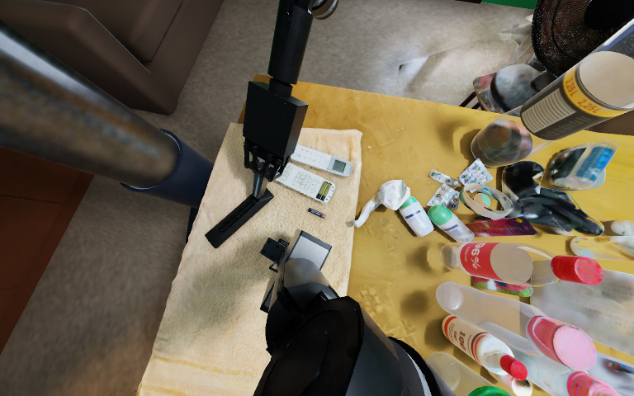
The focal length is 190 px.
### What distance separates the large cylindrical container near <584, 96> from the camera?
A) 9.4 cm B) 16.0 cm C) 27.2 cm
C) 27.2 cm

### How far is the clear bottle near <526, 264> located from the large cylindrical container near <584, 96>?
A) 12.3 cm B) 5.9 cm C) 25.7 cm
C) 25.7 cm

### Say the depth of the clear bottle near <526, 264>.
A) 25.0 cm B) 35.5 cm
A) 25.0 cm

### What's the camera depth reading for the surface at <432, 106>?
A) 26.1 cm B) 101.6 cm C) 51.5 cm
C) 51.5 cm

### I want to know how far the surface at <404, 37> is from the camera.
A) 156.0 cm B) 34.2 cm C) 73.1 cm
A) 156.0 cm

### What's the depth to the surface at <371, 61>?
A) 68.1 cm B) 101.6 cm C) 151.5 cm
C) 151.5 cm

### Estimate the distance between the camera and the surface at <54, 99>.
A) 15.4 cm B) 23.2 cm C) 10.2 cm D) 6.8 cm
B) 23.2 cm

